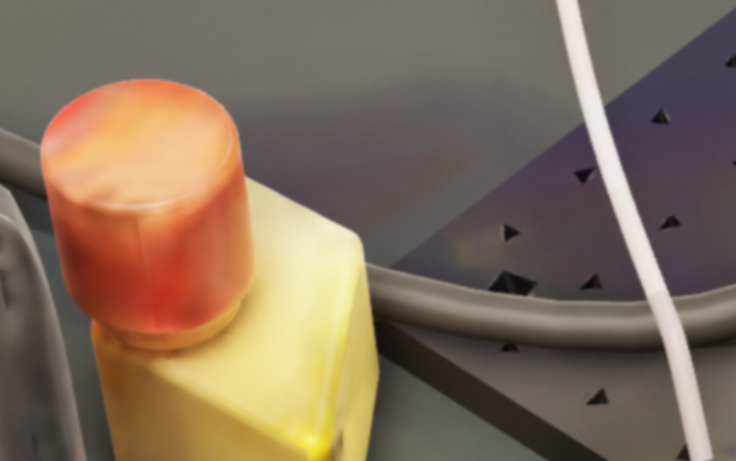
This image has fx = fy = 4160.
1. depth of the yellow block @ (271, 415)
Reply in plain English.
Approximately 84.8 cm.
2. How far apart are the yellow block @ (271, 415) and the spot at (225, 71) in real space, point to point? Reply in plain English.
Just about 17.2 cm.
3. Camera distance of the spot at (225, 71)? Reply in plain English.
100.1 cm, roughly.
4. how far is the spot at (118, 417) from the spot at (163, 95) in real life
Reply in plain English.
Just about 7.6 cm.
5. If I'm looking through this camera, how far away is the spot at (162, 454)? Reply in plain English.
Its depth is about 88.2 cm.
6. What's the camera depth reading for the spot at (461, 458)? Reply in plain English.
Roughly 89.7 cm.
7. Can you tell how far the spot at (118, 417) is from the camera? Reply in plain English.
The depth is 88.4 cm.
8. Estimate the camera's range to the spot at (650, 399). Reply in plain English.
88.8 cm or so.
